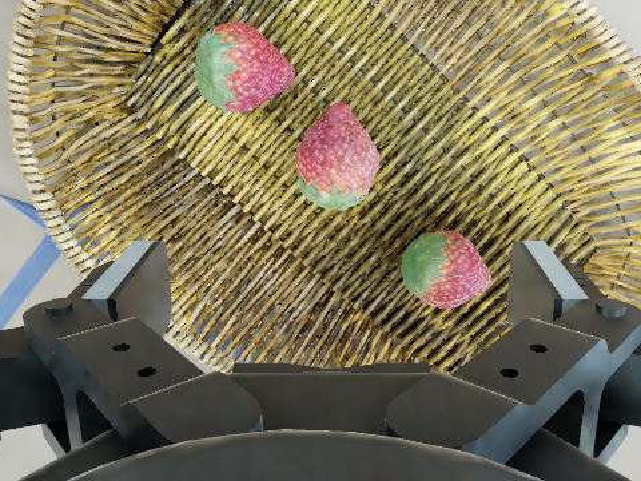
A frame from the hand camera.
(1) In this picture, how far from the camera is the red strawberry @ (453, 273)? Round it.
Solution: 27 cm
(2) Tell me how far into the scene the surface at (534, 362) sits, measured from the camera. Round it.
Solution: 10 cm
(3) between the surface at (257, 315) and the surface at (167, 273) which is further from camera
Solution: the surface at (257, 315)
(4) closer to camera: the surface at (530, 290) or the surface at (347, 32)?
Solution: the surface at (530, 290)
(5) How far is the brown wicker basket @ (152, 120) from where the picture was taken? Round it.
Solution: 28 cm
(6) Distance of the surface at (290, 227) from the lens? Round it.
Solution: 30 cm
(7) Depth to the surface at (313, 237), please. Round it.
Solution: 30 cm
